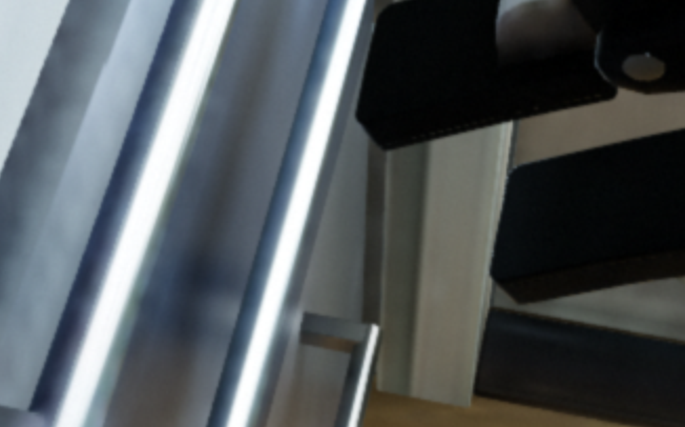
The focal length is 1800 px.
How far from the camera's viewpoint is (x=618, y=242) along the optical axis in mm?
263

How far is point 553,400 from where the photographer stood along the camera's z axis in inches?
48.69

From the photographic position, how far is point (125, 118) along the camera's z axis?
1.432ft

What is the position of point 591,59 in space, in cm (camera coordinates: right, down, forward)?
(3.1, -1.9, 22.9)

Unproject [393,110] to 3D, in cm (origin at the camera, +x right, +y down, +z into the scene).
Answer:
(0.7, -1.4, 24.4)

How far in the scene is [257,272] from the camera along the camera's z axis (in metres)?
0.507

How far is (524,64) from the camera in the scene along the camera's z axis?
0.771 feet

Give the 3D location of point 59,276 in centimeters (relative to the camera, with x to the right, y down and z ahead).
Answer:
(-6.3, 1.4, 40.2)

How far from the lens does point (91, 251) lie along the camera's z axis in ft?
1.035

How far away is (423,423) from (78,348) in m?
0.948

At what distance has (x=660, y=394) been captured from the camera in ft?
4.070

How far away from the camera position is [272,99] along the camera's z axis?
655mm

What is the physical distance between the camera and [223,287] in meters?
0.622
